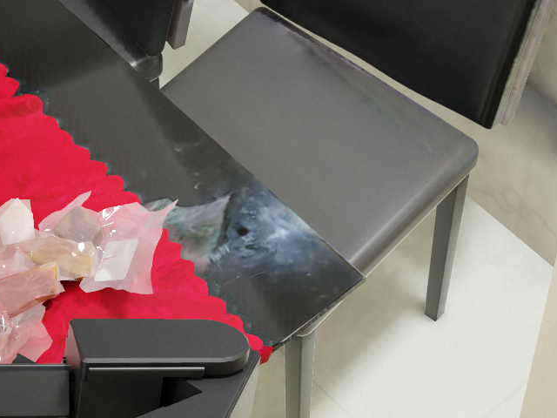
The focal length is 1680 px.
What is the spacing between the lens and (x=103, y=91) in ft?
6.911

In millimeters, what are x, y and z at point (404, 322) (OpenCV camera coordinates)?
(210, 189, 2805)

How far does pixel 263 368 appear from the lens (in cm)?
275.3

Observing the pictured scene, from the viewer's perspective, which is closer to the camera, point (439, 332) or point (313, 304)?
point (313, 304)

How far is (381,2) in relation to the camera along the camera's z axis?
2.427 meters

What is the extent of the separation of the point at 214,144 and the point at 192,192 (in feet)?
0.250

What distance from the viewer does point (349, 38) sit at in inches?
98.17

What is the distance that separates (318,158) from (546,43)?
1.294 ft

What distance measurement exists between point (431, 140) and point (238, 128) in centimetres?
28.0

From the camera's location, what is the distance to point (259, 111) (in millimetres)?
2470

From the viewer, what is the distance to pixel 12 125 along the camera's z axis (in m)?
2.070

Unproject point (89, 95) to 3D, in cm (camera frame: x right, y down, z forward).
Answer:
(-23.7, -14.2, 210.3)

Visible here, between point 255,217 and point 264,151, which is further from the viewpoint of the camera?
point 264,151

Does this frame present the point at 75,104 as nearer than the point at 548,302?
No

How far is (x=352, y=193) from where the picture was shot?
7.812 feet

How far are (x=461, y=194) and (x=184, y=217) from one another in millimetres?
656

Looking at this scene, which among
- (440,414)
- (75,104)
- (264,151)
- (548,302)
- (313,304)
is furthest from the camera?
(440,414)

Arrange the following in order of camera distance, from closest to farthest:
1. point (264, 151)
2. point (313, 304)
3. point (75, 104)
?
point (313, 304) → point (75, 104) → point (264, 151)

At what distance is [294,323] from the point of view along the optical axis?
6.267 ft

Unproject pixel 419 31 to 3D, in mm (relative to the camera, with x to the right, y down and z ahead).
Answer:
(203, -254, 2412)

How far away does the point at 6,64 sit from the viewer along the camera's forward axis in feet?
6.998

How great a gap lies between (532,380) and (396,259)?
4.387 ft

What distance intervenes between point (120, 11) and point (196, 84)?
0.154 metres
